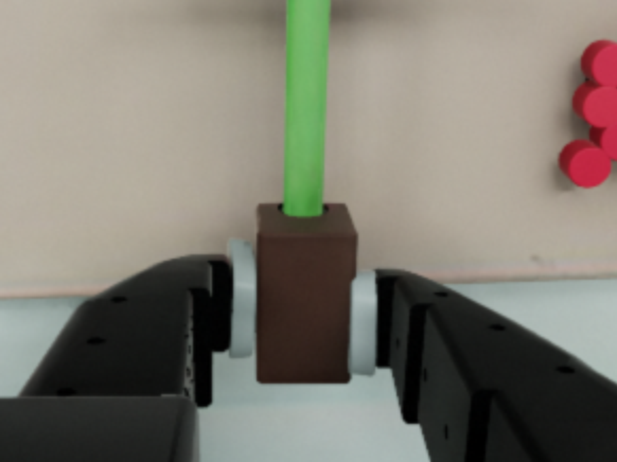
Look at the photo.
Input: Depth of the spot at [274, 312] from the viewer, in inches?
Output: Approximately 4.3 inches
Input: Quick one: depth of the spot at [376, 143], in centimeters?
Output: Approximately 13.5 centimeters
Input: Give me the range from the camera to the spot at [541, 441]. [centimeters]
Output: Approximately 7.0 centimeters
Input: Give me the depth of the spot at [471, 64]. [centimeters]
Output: Approximately 13.2 centimeters
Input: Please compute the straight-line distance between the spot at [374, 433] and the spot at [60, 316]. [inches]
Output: Approximately 2.4 inches
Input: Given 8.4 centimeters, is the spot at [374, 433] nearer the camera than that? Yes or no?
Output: No
